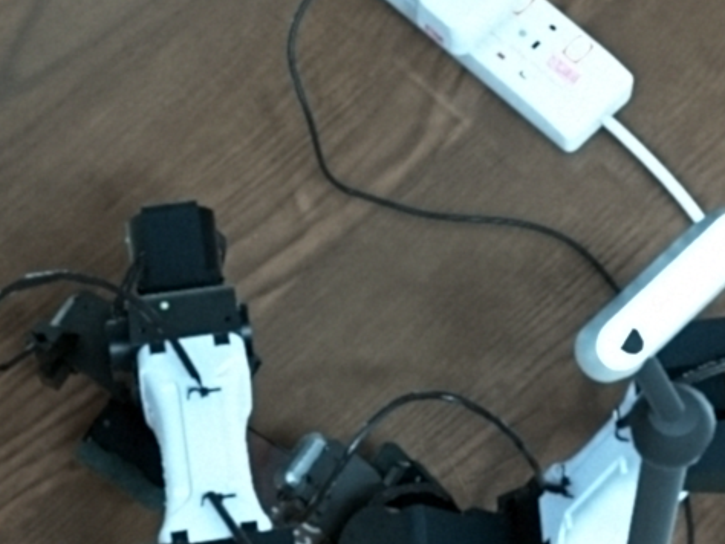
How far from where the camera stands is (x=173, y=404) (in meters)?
1.959

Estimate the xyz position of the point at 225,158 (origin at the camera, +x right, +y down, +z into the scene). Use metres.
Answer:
(-0.097, -0.081, 2.390)

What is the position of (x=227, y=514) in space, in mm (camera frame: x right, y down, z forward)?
(-75, 135, 1867)

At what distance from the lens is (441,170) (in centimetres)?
238.4

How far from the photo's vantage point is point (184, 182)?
93.78 inches

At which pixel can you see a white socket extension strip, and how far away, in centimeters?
(493, 37), 239.4 centimeters

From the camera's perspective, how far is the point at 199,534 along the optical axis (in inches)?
73.49

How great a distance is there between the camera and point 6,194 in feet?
7.807

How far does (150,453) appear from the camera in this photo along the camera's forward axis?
2.182 m

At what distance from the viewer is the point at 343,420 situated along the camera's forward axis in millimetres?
2307

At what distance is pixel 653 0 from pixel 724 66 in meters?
0.073

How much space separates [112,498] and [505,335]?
294 mm

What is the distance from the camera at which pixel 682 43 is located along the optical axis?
2424 millimetres

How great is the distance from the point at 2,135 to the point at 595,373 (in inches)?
44.64

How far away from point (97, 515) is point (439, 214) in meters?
0.322
